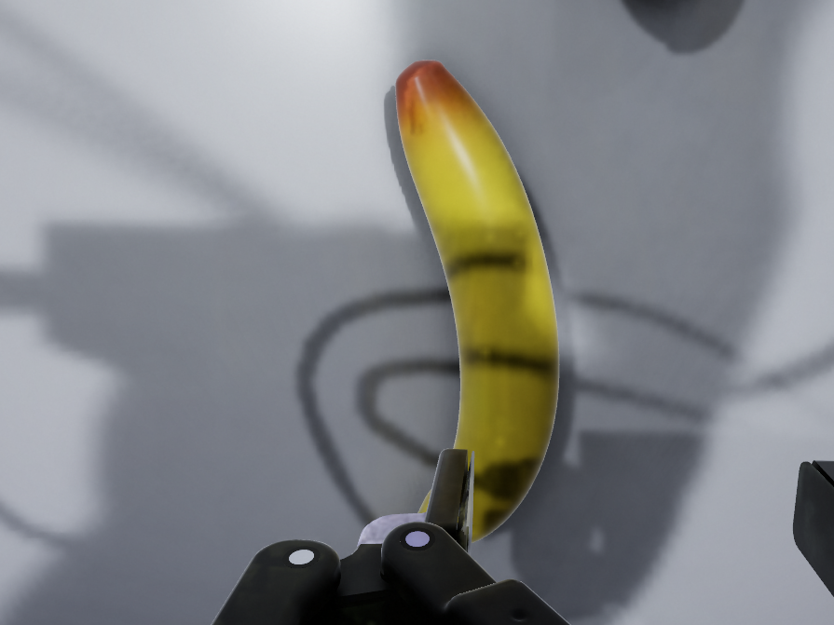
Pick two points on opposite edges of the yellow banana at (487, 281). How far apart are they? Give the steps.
Physical span ≈ 14.4 cm
Edges: (452, 74), (524, 498)
Span in pixels = √((524 - 452)² + (498 - 74)²) = 430 px
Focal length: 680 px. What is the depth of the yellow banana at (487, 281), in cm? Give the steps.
Depth = focal length × physical span / span in pixels = 680 × 14.4 / 430 = 22.8 cm
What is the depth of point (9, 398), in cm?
22.6
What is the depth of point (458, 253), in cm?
21.6
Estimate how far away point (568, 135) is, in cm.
24.5
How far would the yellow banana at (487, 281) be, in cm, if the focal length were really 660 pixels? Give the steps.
Depth = focal length × physical span / span in pixels = 660 × 14.4 / 430 = 22.1 cm
